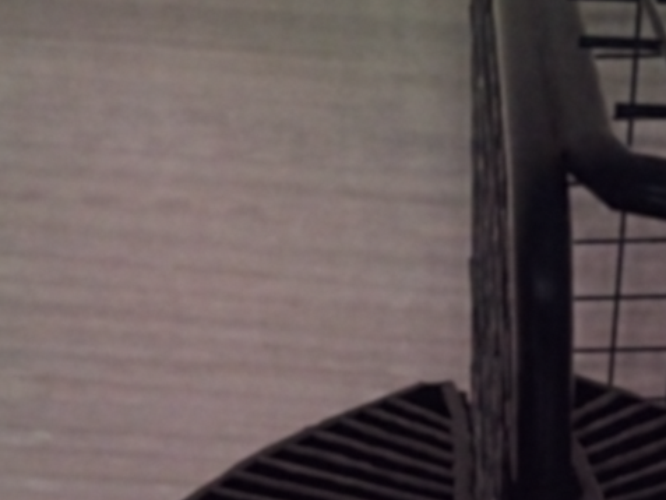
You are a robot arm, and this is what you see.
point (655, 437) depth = 12.5 cm
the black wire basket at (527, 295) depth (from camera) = 9.2 cm
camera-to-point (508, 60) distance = 11.0 cm
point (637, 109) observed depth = 9.1 cm
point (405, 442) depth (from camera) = 12.3 cm
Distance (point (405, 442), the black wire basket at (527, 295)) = 3.5 cm
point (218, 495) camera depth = 11.2 cm
